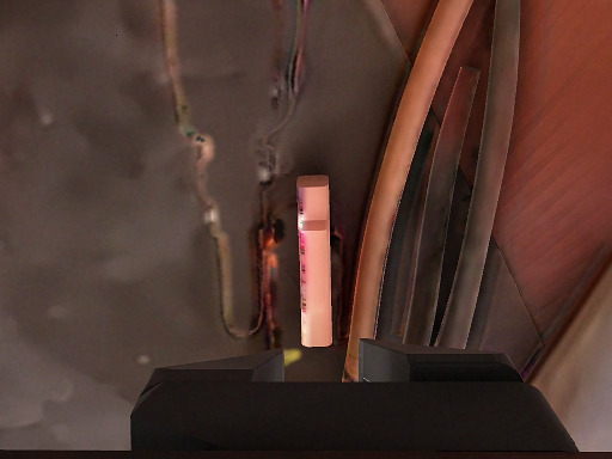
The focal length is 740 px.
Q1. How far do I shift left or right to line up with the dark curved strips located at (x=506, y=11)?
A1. right 54 mm

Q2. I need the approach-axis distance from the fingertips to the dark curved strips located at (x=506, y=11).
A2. roughly 32 mm

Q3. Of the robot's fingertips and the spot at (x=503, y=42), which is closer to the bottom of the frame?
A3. the robot's fingertips

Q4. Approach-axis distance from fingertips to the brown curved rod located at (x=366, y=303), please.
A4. roughly 52 mm

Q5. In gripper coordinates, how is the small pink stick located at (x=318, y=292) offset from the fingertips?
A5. left 0 mm, then up 7 mm, then forward 42 mm

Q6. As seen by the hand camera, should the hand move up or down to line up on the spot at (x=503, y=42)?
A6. up

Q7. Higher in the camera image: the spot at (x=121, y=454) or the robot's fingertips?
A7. the robot's fingertips

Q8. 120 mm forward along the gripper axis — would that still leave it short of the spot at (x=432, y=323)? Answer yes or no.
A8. no

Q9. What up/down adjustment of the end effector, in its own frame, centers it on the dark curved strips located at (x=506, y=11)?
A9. up 96 mm

